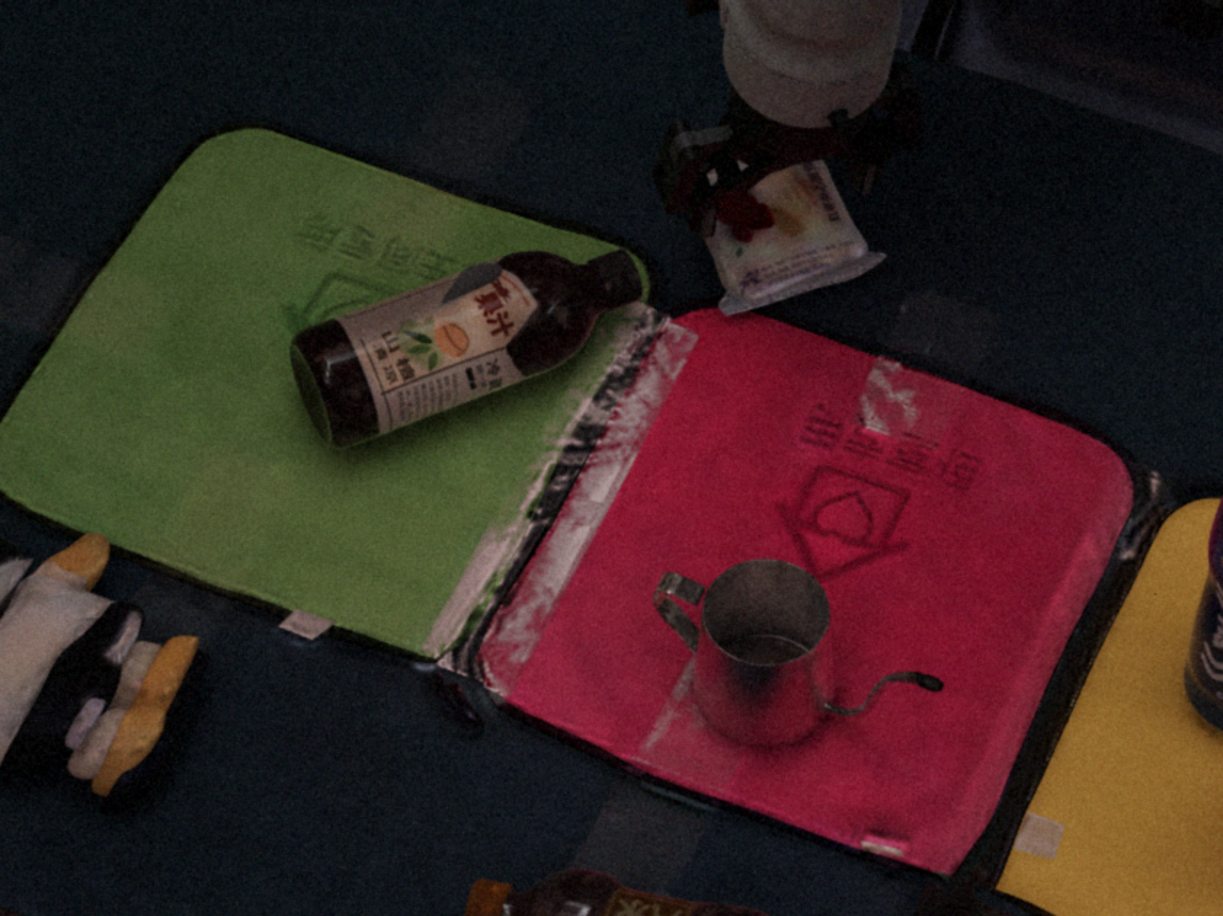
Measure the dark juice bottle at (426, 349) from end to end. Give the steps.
Physical size ≈ 17.5 cm
Edge pixels: (301, 397), (603, 283)
Apparent size = sqrt((603 - 301)^2 + (397 - 283)^2) = 323 px
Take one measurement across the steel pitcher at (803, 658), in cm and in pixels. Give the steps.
Physical size ≈ 9.0 cm
Edge pixels: (768, 558), (824, 718)
Apparent size = sqrt((824 - 768)^2 + (718 - 558)^2) = 170 px
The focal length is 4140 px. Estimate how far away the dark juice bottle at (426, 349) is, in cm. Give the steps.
Distance from the camera = focal length * physical size / apparent size = 4140 * 17.5 / 323 = 224.3 cm
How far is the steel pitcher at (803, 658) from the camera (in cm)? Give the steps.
Distance from the camera = focal length * physical size / apparent size = 4140 * 9.0 / 170 = 219.2 cm
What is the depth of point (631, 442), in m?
2.25
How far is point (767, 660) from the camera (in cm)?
216.7
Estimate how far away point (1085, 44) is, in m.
2.59
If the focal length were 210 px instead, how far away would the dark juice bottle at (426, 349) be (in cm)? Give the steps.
Distance from the camera = focal length * physical size / apparent size = 210 * 17.5 / 323 = 11.4 cm
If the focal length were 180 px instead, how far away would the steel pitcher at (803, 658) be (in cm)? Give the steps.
Distance from the camera = focal length * physical size / apparent size = 180 * 9.0 / 170 = 9.5 cm
